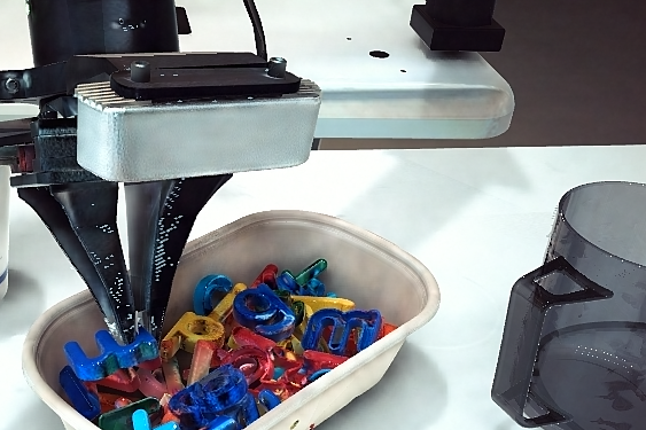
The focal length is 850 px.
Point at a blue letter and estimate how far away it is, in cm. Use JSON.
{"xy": [127, 354], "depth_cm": 32.6}
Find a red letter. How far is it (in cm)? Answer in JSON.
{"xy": [300, 365], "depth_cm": 36.2}
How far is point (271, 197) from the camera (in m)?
0.549
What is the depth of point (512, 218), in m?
0.541
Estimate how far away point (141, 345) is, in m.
0.328
